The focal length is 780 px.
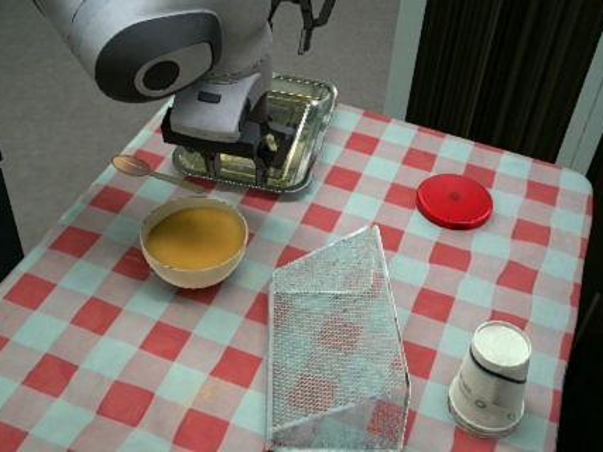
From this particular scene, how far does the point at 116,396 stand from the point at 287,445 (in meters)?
0.173

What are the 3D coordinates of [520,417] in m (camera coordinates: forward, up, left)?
(0.743, -0.183, -0.210)

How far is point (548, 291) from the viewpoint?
35.05 inches

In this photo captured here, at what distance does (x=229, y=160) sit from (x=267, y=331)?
11.50 inches

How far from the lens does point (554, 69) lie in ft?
4.423

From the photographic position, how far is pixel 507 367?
0.682m

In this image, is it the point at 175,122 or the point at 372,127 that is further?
the point at 372,127

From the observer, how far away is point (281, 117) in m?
1.104

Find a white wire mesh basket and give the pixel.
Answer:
(287, 425)

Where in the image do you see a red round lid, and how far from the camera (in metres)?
[445,209], 0.963 metres

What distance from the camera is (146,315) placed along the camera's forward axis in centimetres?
83.1

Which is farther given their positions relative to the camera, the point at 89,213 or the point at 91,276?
the point at 89,213

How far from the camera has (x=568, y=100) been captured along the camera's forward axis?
4.339 ft

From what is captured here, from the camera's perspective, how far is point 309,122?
1.101 metres

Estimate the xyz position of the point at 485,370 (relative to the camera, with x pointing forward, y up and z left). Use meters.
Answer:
(0.693, -0.129, -0.164)

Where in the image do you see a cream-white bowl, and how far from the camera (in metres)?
(158, 212), 0.872 metres

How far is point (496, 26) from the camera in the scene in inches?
59.58

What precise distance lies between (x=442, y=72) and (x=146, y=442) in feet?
4.176

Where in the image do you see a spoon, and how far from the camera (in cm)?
(130, 167), 100.4 cm

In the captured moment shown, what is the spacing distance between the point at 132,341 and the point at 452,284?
361 millimetres

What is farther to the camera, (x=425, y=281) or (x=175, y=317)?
(x=425, y=281)
